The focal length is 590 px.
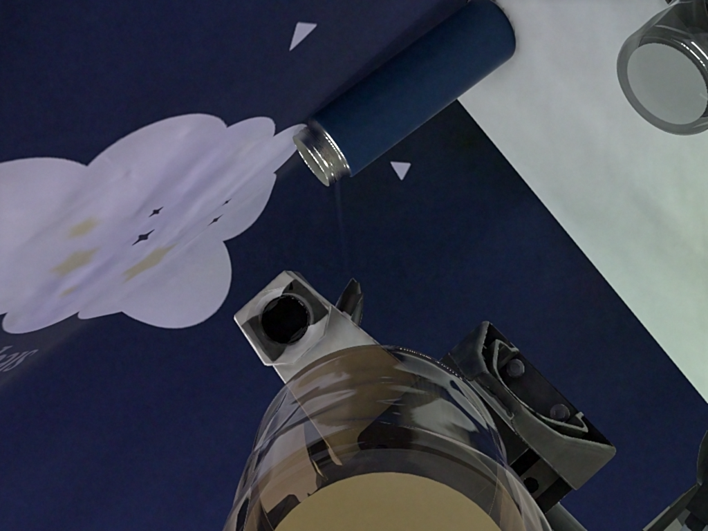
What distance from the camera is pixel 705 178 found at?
0.443 meters

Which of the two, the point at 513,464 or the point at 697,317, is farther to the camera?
the point at 697,317

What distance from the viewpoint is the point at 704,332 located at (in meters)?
0.581

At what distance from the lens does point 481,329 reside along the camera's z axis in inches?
8.16

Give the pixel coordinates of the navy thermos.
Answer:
(398, 86)

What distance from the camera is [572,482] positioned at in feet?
0.620

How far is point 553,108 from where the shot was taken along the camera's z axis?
0.552m

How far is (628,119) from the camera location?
18.61 inches

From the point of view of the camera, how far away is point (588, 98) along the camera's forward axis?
1.635 ft

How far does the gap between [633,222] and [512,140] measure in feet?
0.540

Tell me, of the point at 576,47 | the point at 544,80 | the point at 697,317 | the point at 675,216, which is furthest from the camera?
the point at 697,317

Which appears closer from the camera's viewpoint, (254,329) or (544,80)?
(254,329)

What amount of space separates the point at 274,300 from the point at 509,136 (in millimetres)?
493

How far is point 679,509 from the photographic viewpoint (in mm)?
1635

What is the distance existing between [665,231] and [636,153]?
84 millimetres

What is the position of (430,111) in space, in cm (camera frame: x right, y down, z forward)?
(6.8, -13.7, 52.4)

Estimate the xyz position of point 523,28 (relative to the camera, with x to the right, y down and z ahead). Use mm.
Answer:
(147, -206, 512)

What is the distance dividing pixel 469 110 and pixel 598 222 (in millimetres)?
200
